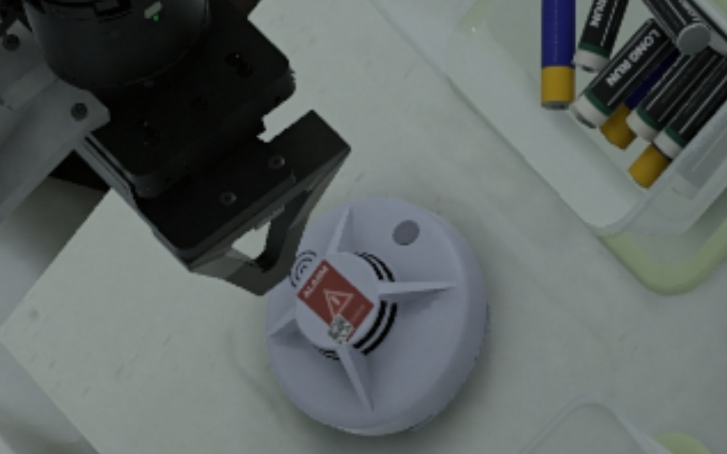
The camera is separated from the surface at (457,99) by 6 feet.
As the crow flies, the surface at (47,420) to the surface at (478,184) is 1 foot.
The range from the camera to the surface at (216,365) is 6 feet.
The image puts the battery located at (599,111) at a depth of 6 feet.
